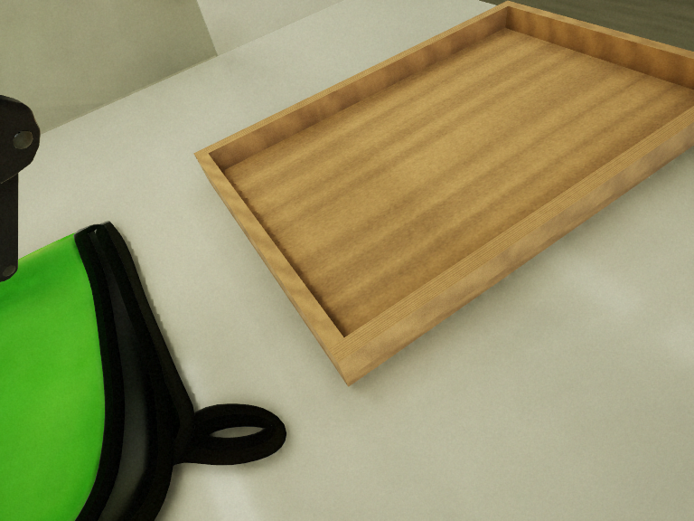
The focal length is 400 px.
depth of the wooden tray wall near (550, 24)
Maybe 31.1 centimeters.
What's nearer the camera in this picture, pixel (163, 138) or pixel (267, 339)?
Closer: pixel (267, 339)
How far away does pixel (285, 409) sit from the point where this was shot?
Depth: 17.8 centimeters.
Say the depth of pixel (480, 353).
Close to 17.9 centimeters.
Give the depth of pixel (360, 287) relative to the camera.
20.2 centimeters or so.
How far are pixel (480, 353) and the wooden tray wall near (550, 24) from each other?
The distance is about 27.8 centimeters.
